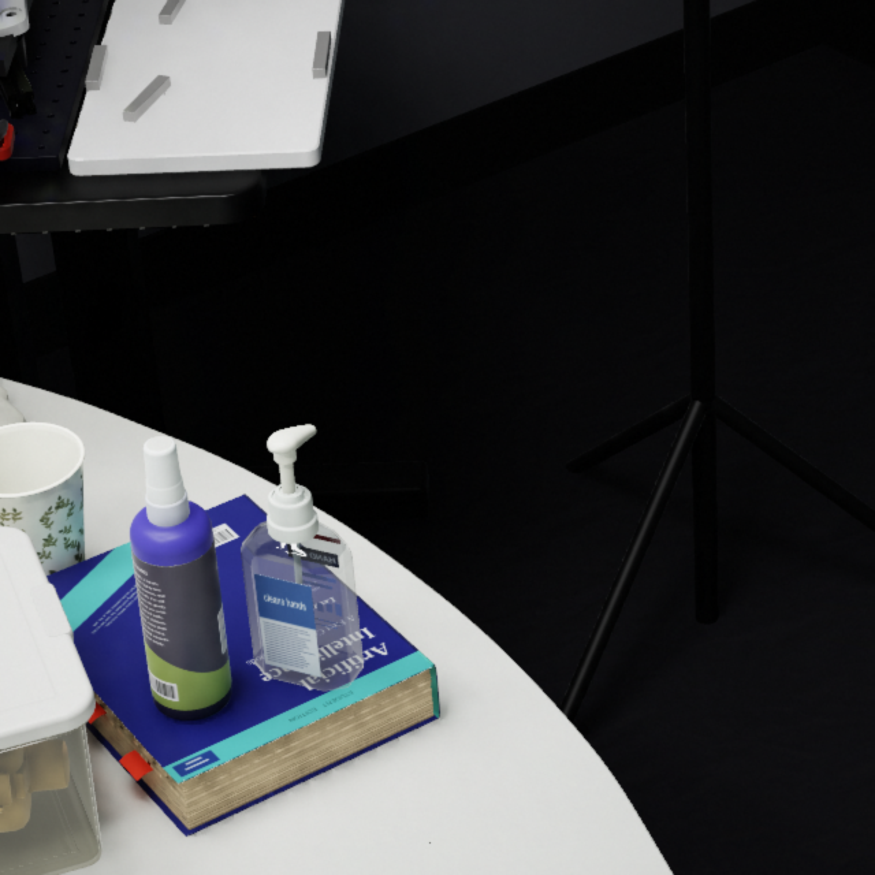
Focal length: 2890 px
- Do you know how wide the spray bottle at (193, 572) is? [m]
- Approx. 0.05 metres
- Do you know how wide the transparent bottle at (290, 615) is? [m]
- Approx. 0.07 metres
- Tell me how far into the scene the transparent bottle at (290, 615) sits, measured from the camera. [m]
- Approx. 1.76 metres
